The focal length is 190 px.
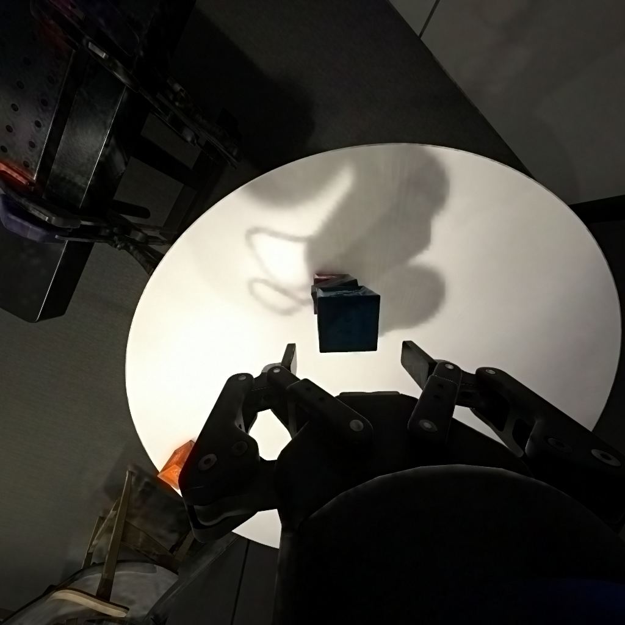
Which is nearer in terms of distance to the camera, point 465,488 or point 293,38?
point 465,488

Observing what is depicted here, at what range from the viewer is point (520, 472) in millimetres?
58

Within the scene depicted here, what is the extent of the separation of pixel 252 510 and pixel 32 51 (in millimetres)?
474

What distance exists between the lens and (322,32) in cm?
76.1

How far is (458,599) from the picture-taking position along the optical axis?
0.074 feet

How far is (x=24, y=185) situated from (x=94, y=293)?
47.65 inches

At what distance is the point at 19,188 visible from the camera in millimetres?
226

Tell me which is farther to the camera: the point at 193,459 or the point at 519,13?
the point at 519,13

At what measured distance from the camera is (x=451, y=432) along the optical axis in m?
0.07

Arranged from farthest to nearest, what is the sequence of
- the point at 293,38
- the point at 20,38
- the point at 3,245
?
the point at 293,38 > the point at 3,245 > the point at 20,38

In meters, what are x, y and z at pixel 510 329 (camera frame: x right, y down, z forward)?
(0.361, 0.031, 0.352)

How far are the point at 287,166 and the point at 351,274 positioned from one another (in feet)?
0.60

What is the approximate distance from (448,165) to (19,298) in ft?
2.23

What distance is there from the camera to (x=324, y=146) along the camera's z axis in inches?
34.43

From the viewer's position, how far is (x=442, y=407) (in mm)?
77

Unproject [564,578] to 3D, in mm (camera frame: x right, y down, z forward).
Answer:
(30, 31, 23)

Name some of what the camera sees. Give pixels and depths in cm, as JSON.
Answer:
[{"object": "blue block", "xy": [346, 323], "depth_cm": 17.6}]

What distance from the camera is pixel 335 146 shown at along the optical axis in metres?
0.88
